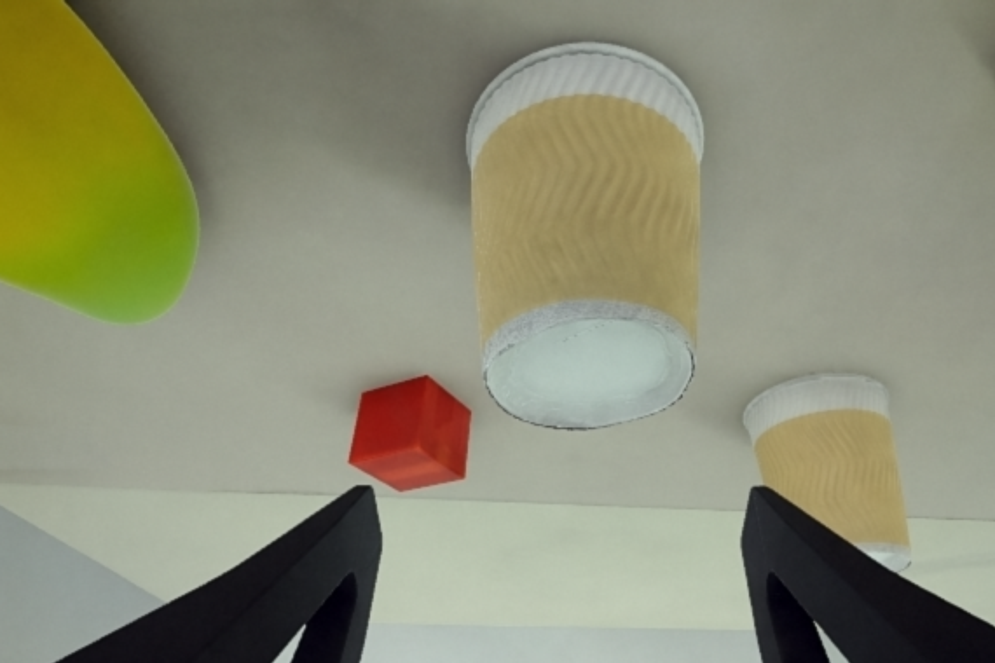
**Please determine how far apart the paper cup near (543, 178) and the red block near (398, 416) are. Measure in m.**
about 0.177 m

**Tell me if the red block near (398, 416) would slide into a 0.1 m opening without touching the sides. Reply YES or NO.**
YES

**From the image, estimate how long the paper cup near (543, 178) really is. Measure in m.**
about 0.103 m

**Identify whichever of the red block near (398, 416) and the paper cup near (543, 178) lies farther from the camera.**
the red block

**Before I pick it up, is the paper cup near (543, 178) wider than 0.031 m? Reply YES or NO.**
YES

